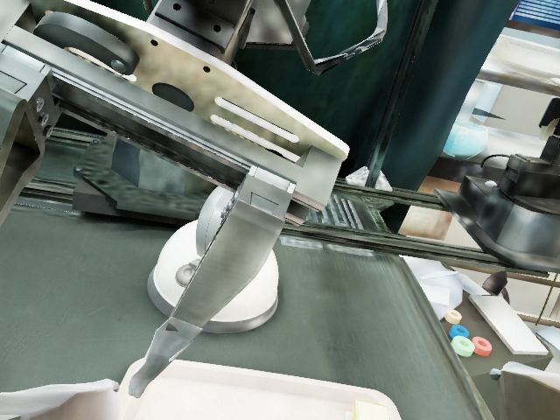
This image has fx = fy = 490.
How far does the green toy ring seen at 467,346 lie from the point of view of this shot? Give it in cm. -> 85 cm
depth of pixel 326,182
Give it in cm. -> 20 cm
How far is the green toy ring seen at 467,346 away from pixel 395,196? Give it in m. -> 0.29 m
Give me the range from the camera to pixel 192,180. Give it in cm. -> 58 cm
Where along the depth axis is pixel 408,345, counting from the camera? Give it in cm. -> 49 cm
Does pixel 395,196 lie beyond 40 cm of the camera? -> Yep
